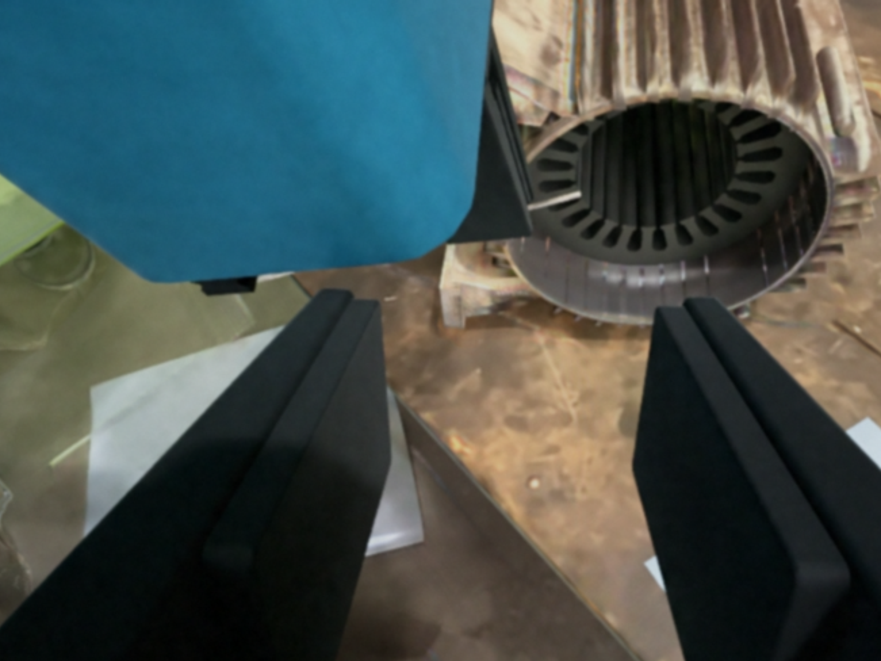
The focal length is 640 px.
1. Depth to the spot at pixel (847,235), please. I need it in inches. A rough figure will do. Just the number.
11
2. Depth to the spot at pixel (682,205), please. I need it in inches. A rough figure will do. Just the number.
13
3. State whether the spot at pixel (847,235) appears left or right of the gripper.
right
4. How far is the spot at pixel (682,205) laterally from where the fingertips are (inches)? A rough figure will do. Just the number. Use signs: + is right.
3
